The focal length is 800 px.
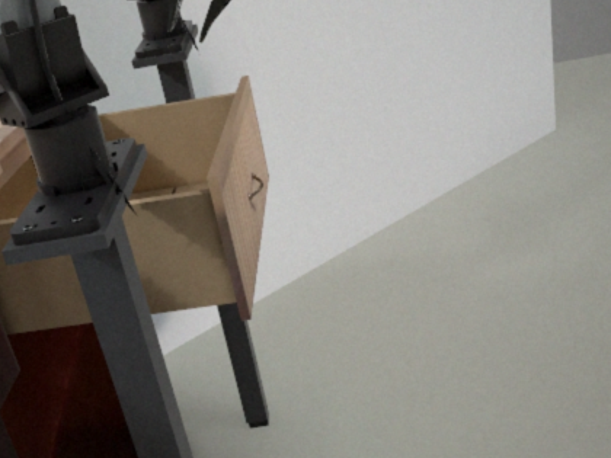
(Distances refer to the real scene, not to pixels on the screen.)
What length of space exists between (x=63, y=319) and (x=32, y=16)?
15.62 inches

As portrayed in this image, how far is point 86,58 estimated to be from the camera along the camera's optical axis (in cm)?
67.8

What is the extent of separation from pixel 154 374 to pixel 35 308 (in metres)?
0.219

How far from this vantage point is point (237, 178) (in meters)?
0.946

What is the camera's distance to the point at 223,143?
0.912 meters

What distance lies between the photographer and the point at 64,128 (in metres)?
0.646

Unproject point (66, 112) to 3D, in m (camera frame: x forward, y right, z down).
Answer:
(0.653, -0.196, -0.095)

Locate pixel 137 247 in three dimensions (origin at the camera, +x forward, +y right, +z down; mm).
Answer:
(865, -182, 21)

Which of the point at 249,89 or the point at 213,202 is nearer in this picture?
the point at 213,202

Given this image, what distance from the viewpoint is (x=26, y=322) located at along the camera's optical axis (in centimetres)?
90.9

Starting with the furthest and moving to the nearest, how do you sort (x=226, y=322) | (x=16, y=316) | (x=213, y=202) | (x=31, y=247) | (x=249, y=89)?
(x=226, y=322), (x=249, y=89), (x=16, y=316), (x=213, y=202), (x=31, y=247)

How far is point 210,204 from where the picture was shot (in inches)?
33.12

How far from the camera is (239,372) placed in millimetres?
1512

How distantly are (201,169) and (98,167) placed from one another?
0.554 metres

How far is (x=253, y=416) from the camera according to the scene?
5.108ft

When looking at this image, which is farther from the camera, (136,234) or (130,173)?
(136,234)

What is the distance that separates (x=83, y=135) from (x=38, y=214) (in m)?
0.074

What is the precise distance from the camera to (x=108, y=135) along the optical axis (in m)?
1.201

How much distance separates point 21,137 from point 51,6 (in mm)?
325

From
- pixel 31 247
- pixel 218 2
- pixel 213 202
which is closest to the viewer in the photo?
pixel 31 247

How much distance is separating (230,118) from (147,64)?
0.247 metres

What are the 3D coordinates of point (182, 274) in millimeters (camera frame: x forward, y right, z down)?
(878, -136, 50)

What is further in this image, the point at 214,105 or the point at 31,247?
the point at 214,105
